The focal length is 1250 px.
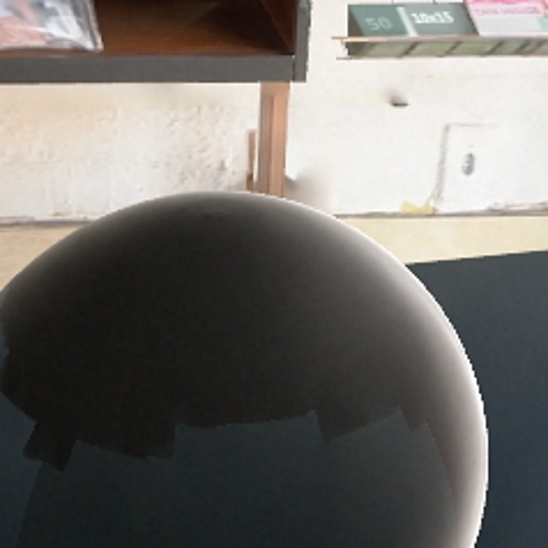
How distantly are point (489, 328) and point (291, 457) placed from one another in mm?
138

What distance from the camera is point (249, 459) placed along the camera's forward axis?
0.562 ft

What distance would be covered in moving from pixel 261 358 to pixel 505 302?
148mm

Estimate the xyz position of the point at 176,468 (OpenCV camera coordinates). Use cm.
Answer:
(-1.3, 2.6, 17.1)

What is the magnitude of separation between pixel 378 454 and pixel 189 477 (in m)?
0.027

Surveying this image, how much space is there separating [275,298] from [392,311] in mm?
20

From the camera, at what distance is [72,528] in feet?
0.568

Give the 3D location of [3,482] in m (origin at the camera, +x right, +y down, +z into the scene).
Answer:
(-0.038, 0.029, 0.179)

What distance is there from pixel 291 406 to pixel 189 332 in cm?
1.8

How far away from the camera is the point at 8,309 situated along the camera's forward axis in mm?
196

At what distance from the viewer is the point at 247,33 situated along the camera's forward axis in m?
1.370

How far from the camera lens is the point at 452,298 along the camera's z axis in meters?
0.313

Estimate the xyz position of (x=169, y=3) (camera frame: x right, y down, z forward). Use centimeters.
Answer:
(-12.2, -31.5, 144.9)

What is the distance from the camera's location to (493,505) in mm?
245

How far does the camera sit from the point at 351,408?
0.178 metres

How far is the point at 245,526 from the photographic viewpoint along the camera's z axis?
0.171 m

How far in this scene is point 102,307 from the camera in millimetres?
183
